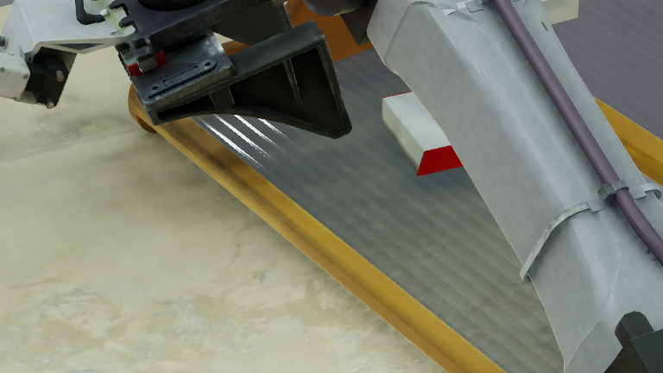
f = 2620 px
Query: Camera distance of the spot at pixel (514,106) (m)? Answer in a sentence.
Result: The spot at pixel (514,106) appears at a camera distance of 1.06 m.
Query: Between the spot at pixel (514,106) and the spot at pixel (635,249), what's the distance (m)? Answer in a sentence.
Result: The direct distance between the spot at pixel (514,106) and the spot at pixel (635,249) works out to 0.08 m.
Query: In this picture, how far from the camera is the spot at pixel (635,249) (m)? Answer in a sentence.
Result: Seen from the camera, the spot at pixel (635,249) lies at a depth of 1.03 m.
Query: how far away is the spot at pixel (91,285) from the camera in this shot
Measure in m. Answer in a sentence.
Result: In camera coordinates, the spot at pixel (91,285) has a depth of 1.38 m.
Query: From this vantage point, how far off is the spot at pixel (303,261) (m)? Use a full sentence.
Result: The distance from the camera to the spot at pixel (303,261) comes out to 1.40 m.
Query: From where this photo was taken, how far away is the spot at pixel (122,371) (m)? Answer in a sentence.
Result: Along the camera's viewing axis, the spot at pixel (122,371) is 1.30 m out.
